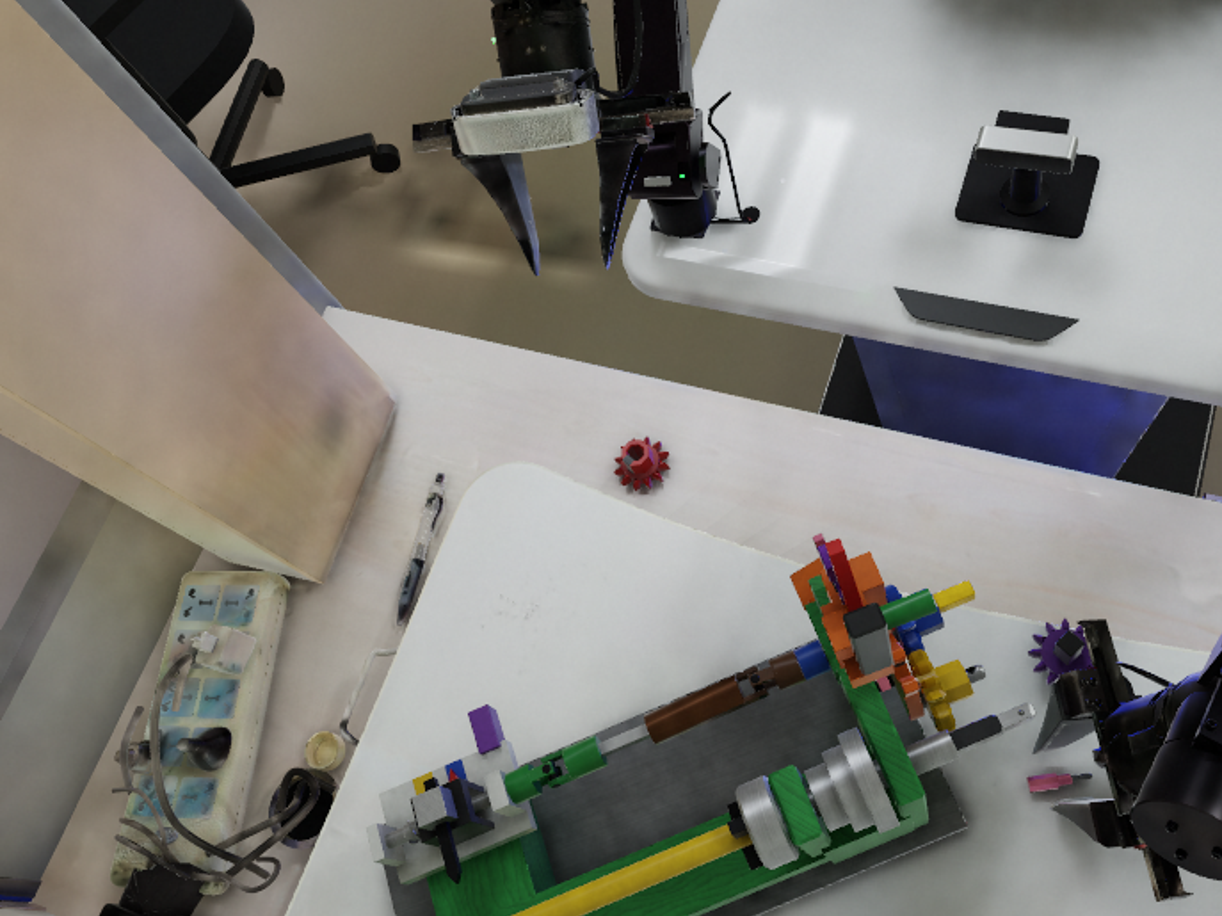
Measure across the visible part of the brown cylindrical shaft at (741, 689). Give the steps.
True size ≈ 10.8 cm
Edges: (647, 730), (799, 665)
Apparent size = sqrt((799 - 647)^2 + (730 - 665)^2) = 165 px
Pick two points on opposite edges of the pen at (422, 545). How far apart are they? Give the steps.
True size ≈ 14.4 cm
Edges: (400, 625), (443, 473)
Apparent size = sqrt((443 - 400)^2 + (625 - 473)^2) = 158 px
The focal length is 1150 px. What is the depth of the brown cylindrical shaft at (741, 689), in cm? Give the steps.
Distance = focal length * true size / apparent size = 1150 * 10.8 / 165 = 75.3 cm
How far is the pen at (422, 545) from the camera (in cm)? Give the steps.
Distance = focal length * true size / apparent size = 1150 * 14.4 / 158 = 104.8 cm
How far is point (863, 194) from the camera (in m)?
1.045
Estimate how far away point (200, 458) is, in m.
0.857
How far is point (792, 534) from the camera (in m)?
0.963
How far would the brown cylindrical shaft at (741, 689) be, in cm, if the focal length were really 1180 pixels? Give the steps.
Distance = focal length * true size / apparent size = 1180 * 10.8 / 165 = 77.2 cm
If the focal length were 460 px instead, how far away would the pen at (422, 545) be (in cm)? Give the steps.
Distance = focal length * true size / apparent size = 460 * 14.4 / 158 = 41.9 cm
